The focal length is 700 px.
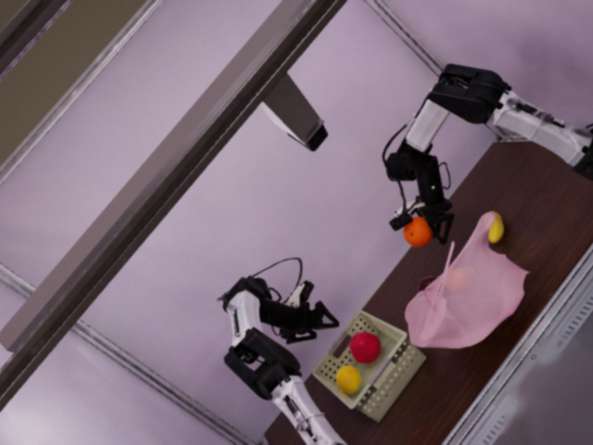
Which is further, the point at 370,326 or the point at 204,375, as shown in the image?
the point at 204,375

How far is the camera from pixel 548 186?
1667mm

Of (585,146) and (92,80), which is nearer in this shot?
(585,146)

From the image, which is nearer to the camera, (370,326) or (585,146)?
(585,146)

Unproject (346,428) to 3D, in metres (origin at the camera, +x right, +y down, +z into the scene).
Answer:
(0.119, 0.494, 1.663)

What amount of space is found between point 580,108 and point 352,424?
3.131 ft

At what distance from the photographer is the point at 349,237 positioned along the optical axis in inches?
80.27

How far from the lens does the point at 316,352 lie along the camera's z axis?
80.57 inches

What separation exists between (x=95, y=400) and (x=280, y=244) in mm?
702

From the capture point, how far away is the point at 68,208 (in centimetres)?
183.2

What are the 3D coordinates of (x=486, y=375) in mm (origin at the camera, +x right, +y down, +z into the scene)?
(381, 305, 1379)

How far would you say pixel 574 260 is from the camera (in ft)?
4.598

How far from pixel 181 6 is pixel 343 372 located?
1044 mm

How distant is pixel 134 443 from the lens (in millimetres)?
1420

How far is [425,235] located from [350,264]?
1.453ft

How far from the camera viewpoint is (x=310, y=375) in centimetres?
200.7

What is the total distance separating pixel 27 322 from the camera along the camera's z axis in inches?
36.18

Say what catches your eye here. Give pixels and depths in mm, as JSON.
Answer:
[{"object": "pink crumpled sheet", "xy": [497, 293], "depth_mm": 1389}, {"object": "bright red apple", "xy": [362, 346], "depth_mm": 1734}, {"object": "yellow lemon", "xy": [351, 385], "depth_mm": 1706}, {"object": "pale green plastic basket", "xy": [392, 381], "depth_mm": 1569}, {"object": "orange", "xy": [422, 237], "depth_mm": 1640}]
